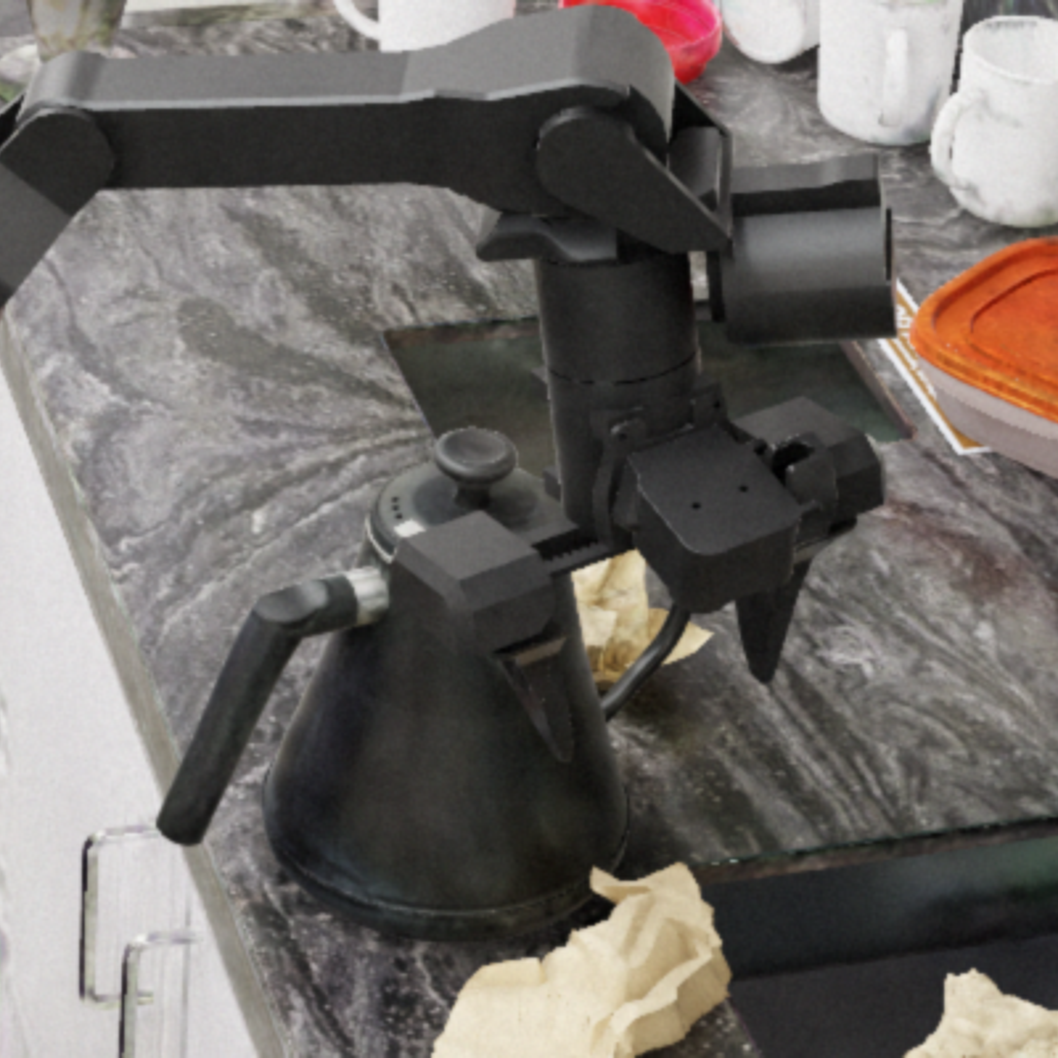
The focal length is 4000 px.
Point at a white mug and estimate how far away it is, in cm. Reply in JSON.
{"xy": [1048, 70], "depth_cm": 217.8}
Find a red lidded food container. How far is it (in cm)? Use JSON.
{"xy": [1038, 453], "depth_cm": 193.7}
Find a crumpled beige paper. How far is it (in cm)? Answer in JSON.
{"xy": [622, 985], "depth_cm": 155.8}
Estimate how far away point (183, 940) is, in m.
1.75
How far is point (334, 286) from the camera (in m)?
2.04
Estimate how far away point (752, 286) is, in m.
1.42
